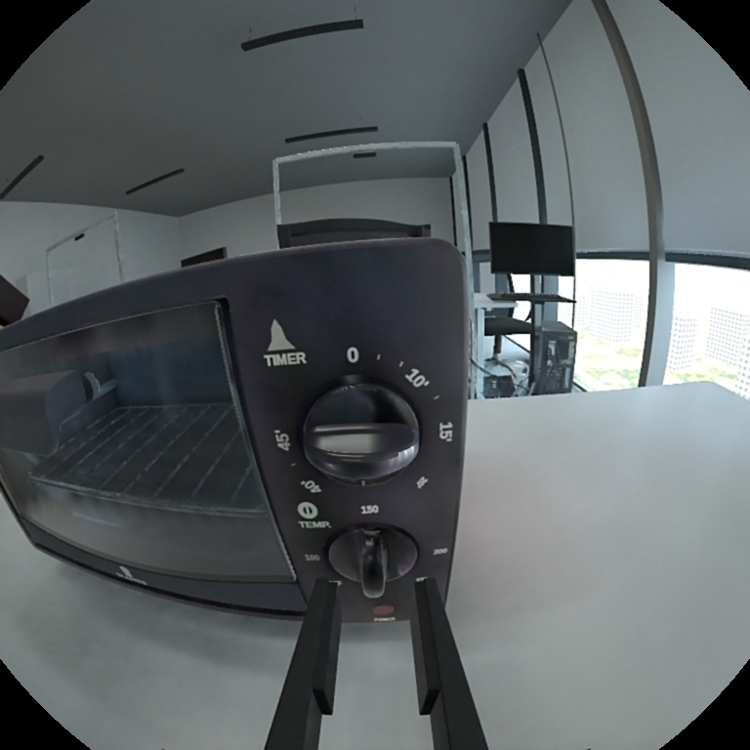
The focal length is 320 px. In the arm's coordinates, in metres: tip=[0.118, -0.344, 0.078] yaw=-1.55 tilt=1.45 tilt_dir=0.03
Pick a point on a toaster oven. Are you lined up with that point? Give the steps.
Toaster oven: at (146, 398)
Going straight down, the gripper lands at: (386, 677)
Offset right in the image ≈ -0.075 m
Offset up in the image ≈ 0.023 m
Image right, in the arm's axes = (cos(yaw), sin(yaw)) = (cos(-1.55), sin(-1.55)) = (0.021, -1.000)
Image up, in the arm's axes = (-sin(yaw), cos(yaw)) = (1.000, 0.021)
Move = offset right · image right + offset up · image up = -0.075 · (0.021, -1.000) + 0.023 · (1.000, 0.021) = (0.021, 0.075) m
New position = tip + move = (0.118, -0.344) + (0.021, 0.075) = (0.139, -0.269) m
Length of the move = √(0.021² + 0.075²) = 0.078 m
Lined up (within 0.02 m)? 0.078 ≥ 0.02, so no
